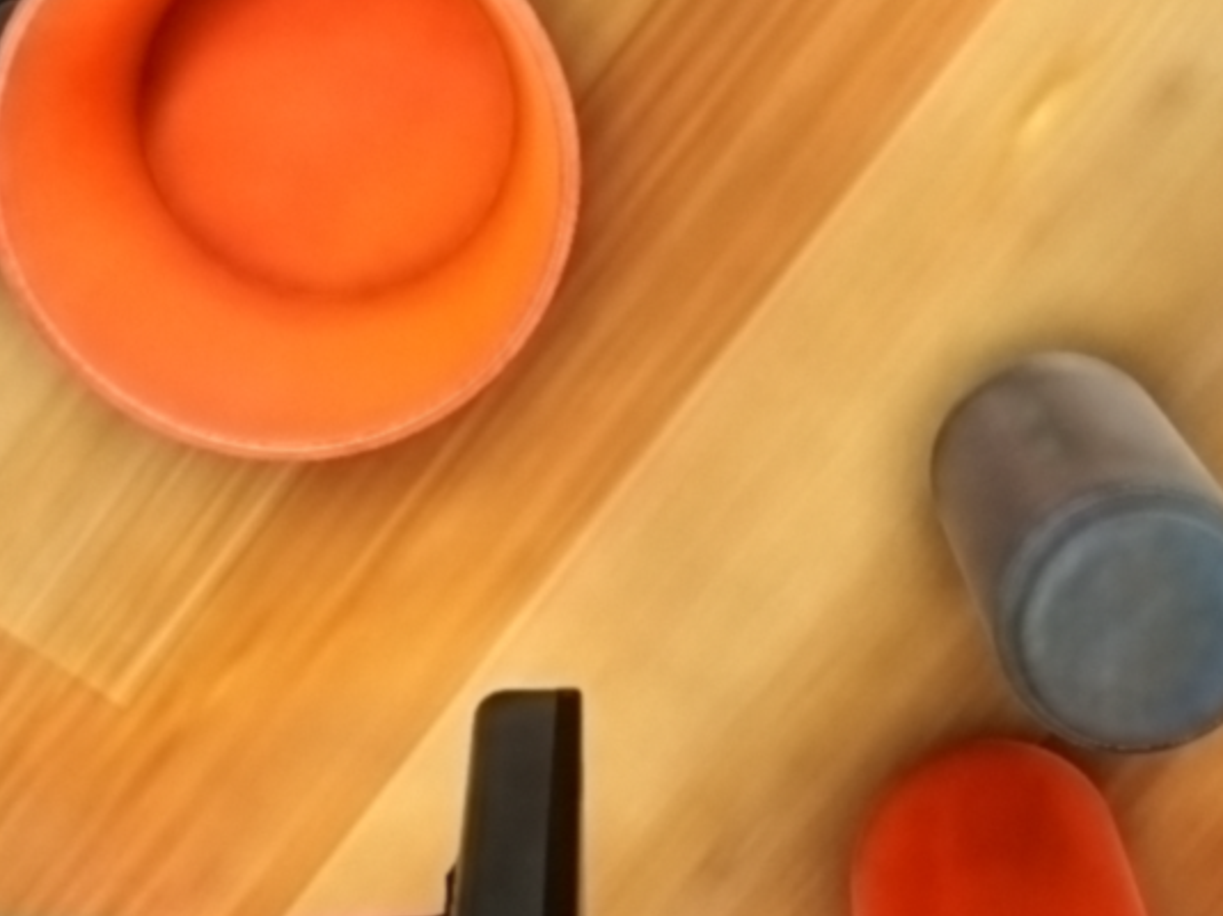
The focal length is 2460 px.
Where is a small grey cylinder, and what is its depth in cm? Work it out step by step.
Location: (1153, 564)
Edges: (987, 636), (1206, 471)
Size in the image = √((1206 − 987)² + (636 − 471)²) = 274 px
Physical size ≈ 2.8 cm
Depth = focal length × physical size ÷ size in the image = 2460 × 2.8 ÷ 274 = 25.1 cm
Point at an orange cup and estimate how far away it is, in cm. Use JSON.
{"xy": [152, 115], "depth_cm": 27.5}
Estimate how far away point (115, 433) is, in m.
0.287
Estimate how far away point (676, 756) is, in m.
0.295
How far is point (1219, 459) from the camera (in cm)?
28.7
